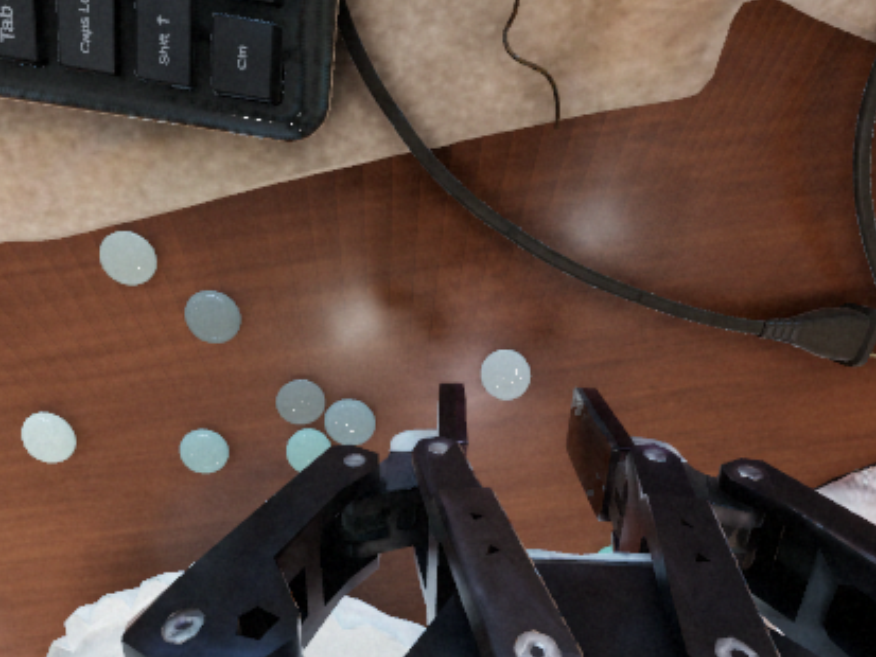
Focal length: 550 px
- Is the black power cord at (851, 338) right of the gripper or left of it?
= right
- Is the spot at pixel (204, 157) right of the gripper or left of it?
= left
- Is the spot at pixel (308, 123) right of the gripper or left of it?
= left
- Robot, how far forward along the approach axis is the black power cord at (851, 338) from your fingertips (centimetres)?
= 2.8
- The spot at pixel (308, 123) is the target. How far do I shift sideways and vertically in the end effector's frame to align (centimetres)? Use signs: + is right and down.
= [-6.1, -8.4]
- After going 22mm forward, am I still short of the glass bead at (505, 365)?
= Yes.
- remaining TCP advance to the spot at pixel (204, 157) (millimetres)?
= 37
